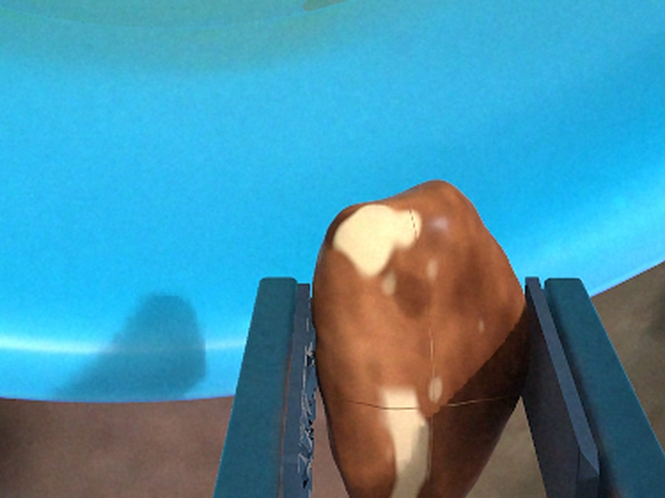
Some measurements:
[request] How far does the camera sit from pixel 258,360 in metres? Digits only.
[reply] 0.178
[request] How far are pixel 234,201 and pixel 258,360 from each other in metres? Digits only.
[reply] 0.107
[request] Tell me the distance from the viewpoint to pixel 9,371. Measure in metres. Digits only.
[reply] 0.255
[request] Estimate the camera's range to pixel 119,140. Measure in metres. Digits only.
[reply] 0.290
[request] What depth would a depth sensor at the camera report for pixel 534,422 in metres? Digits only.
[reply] 0.194
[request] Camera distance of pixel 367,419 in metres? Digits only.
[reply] 0.196
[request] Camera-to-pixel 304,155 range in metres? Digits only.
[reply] 0.289
